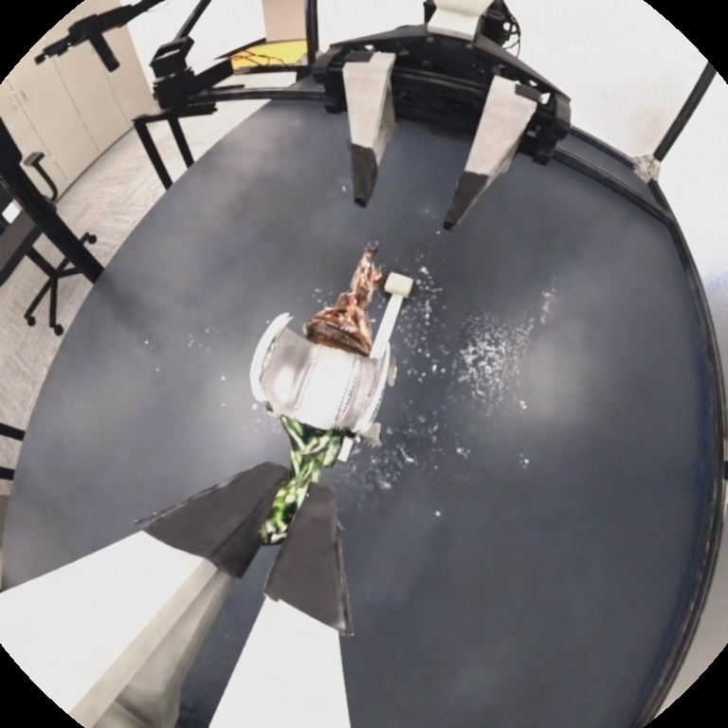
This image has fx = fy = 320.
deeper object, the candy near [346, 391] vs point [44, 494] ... point [44, 494]
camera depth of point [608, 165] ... 15.1 inches
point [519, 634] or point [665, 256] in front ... point [519, 634]
